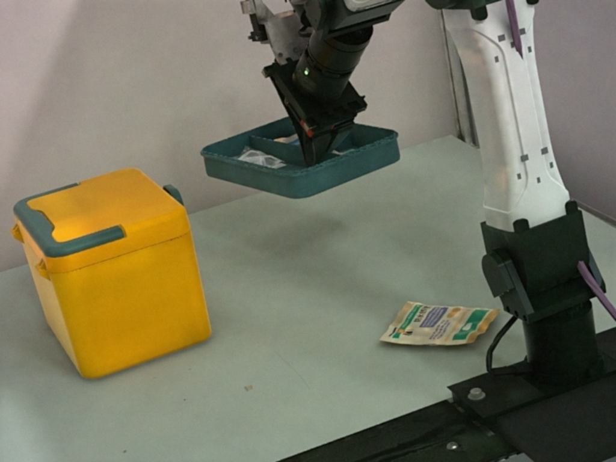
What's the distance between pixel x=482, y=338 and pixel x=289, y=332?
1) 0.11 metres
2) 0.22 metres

2)

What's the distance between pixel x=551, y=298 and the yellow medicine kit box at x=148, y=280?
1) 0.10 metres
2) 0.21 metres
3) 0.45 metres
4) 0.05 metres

3)

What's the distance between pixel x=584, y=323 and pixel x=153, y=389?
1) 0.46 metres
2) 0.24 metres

1)

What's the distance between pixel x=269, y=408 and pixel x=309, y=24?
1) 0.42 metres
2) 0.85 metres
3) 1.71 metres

1)

